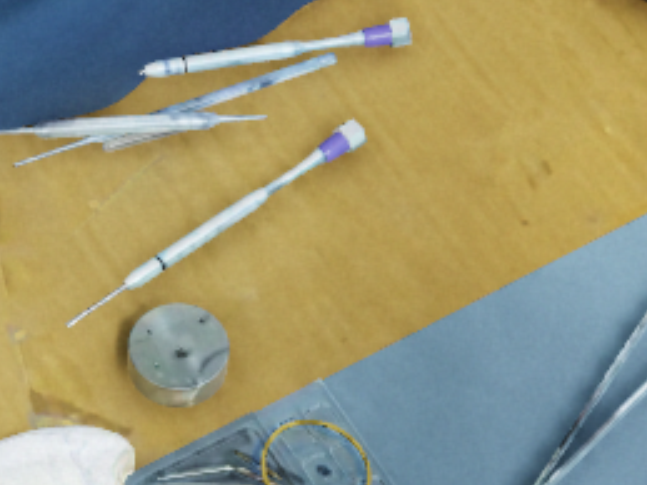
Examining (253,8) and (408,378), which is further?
(253,8)

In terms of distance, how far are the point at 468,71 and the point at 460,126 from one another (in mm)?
22

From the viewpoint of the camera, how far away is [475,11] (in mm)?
909

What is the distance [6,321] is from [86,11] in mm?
111

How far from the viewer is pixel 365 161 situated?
2.865ft

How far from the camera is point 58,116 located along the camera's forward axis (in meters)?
0.87

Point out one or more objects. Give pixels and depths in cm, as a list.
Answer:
- silver screwdriver (141, 276): 83.7 cm
- round metal block (173, 376): 81.2 cm

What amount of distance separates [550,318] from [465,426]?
0.152ft

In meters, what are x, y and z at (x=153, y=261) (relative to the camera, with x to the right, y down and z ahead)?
(-0.050, 0.006, 0.840)

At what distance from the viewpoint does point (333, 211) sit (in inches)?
33.93

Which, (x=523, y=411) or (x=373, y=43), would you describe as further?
(x=373, y=43)

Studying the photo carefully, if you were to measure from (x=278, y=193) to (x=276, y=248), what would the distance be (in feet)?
0.07

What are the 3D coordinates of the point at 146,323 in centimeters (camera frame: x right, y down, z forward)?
(-5.1, 2.3, 82.1)

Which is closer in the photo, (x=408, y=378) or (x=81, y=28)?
(x=408, y=378)

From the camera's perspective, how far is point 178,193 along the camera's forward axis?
33.89 inches

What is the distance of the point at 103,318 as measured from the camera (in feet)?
2.74

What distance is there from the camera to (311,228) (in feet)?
2.81

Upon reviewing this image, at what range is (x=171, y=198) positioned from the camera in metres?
0.86
